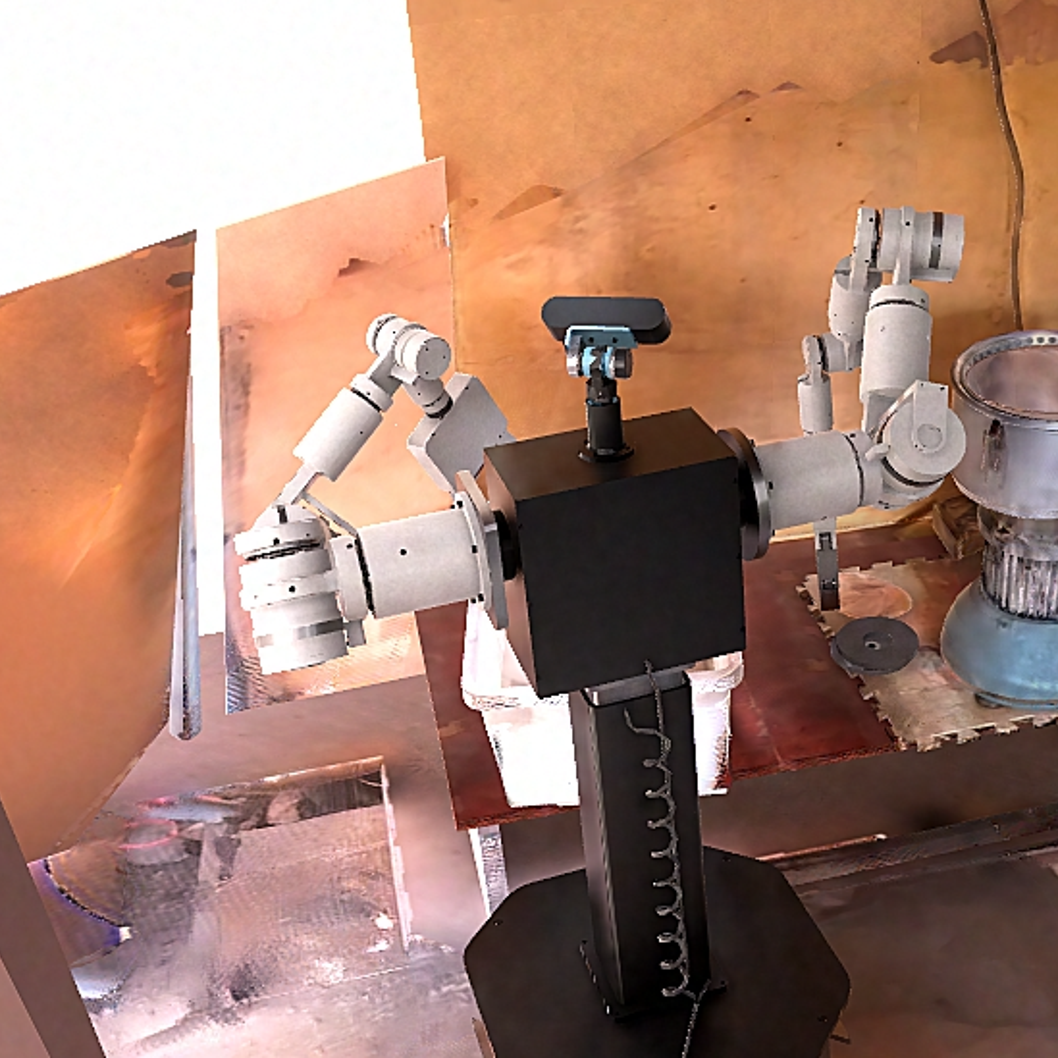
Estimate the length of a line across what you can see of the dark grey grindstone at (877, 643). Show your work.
Actual size ≈ 14.7 cm
Edge pixels: (836, 643), (918, 643)
Apparent size = 918 - 836 = 82 px
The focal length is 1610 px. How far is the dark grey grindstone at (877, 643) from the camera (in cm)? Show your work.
Distance from the camera = focal length × actual size / apparent size = 1610 × 14.7 / 82 = 288.6 cm
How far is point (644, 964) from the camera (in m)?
2.288
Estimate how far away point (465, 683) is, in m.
2.498
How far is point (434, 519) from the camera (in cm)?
196.9
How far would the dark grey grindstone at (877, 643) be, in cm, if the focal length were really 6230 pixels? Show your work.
Distance from the camera = focal length × actual size / apparent size = 6230 × 14.7 / 82 = 1116.8 cm
